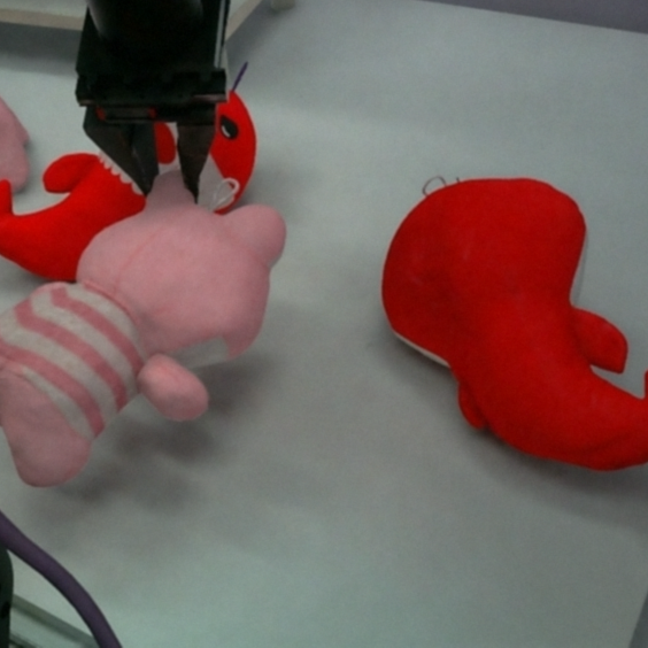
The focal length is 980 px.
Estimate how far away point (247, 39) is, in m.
0.946
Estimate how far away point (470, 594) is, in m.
0.487
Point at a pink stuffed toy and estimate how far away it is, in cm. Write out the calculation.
Pixel: (133, 303)
Endpoints: (7, 441), (278, 211)
Apparent span = √((278 - 7)² + (441 - 211)²) = 355 px
Actual span ≈ 18.9 cm
Distance from the camera = focal length · actual span / apparent span = 980 · 18.9 / 355 = 52.2 cm
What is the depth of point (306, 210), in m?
0.734
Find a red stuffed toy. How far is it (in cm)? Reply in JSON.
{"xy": [531, 353], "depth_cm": 50.6}
